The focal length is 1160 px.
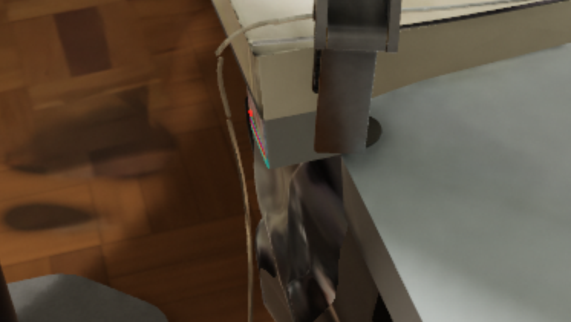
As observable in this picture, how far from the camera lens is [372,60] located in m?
0.464

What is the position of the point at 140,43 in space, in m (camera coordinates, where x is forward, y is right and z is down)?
(2.018, -0.248, -0.200)

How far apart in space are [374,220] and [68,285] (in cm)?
109.8

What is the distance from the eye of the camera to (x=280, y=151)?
76.1 centimetres

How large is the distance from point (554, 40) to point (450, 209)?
0.526 feet

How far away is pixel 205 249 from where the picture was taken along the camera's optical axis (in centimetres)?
159.8

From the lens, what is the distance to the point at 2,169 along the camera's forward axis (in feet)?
5.804

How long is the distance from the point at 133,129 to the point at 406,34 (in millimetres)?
1289

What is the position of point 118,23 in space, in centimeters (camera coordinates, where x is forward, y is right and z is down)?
(207.4, -29.2, -24.0)

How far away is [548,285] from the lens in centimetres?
43.8

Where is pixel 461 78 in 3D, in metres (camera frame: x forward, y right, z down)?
(0.549, 0.084, -0.039)

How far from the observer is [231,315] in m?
1.496

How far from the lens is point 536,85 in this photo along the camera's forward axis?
541mm

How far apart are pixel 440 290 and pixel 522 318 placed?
0.034 m

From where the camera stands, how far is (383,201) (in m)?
0.483

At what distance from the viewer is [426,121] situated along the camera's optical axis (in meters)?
0.525
